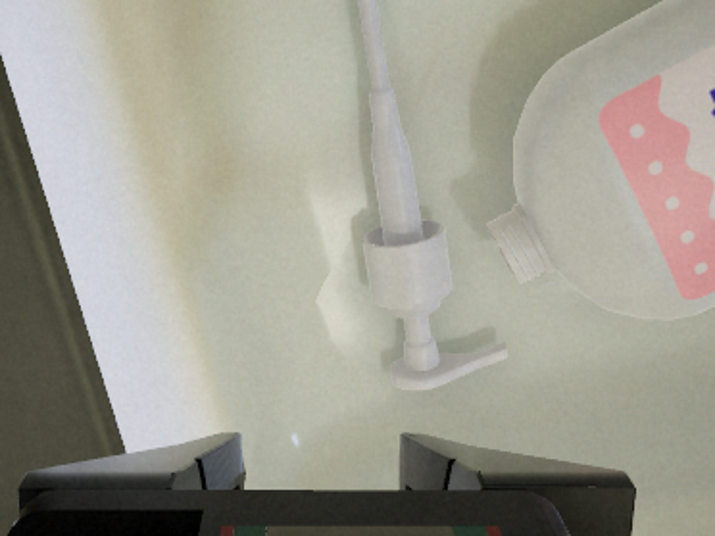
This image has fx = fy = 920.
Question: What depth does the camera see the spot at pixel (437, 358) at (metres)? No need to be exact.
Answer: 0.33

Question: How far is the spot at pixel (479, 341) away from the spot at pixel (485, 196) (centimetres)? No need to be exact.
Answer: 5

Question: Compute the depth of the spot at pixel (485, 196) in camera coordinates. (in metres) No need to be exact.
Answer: 0.33

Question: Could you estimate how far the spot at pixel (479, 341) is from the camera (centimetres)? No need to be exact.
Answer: 34

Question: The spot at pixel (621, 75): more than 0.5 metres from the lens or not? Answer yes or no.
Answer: No

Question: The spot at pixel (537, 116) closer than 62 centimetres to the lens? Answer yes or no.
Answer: Yes

